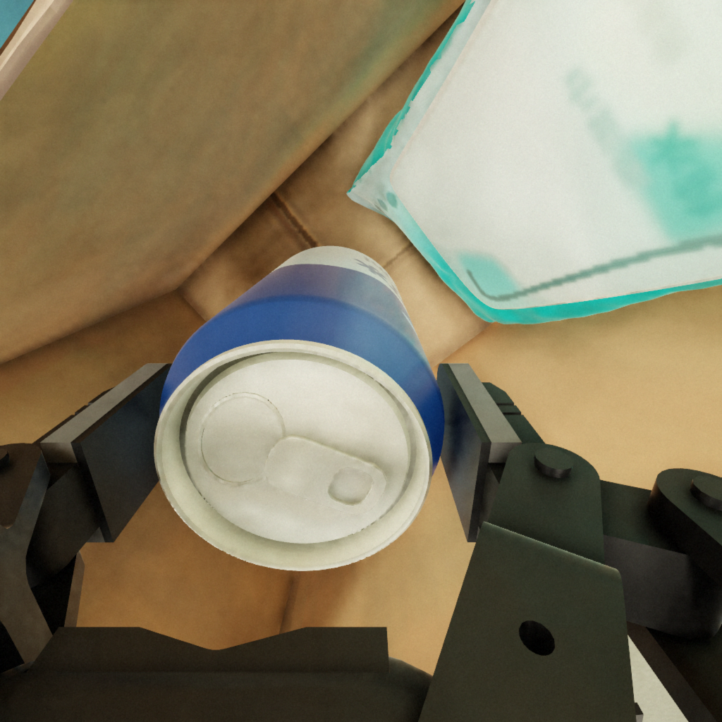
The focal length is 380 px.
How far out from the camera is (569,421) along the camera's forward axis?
0.397 feet

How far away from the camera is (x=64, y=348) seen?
12.7cm

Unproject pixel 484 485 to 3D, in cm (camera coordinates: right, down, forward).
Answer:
(2.1, 2.1, 6.5)

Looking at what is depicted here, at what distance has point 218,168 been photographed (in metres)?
0.106

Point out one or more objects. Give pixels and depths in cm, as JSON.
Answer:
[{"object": "drink can", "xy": [286, 369], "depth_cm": 7.0}]

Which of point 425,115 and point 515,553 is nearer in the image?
point 515,553

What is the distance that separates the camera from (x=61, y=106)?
0.053 m

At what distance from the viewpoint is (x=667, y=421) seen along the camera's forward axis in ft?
0.329

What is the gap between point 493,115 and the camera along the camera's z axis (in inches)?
3.25

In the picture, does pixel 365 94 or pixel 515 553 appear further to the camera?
pixel 365 94

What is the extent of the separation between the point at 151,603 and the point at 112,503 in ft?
0.198

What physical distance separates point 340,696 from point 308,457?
0.047 m

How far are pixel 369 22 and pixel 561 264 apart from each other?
79mm

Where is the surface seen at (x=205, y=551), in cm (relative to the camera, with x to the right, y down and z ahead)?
(-5.4, 6.6, 13.1)

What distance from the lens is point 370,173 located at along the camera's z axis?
0.480 ft

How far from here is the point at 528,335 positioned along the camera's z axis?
16.9 centimetres

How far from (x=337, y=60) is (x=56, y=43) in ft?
0.255

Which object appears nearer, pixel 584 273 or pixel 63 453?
pixel 63 453
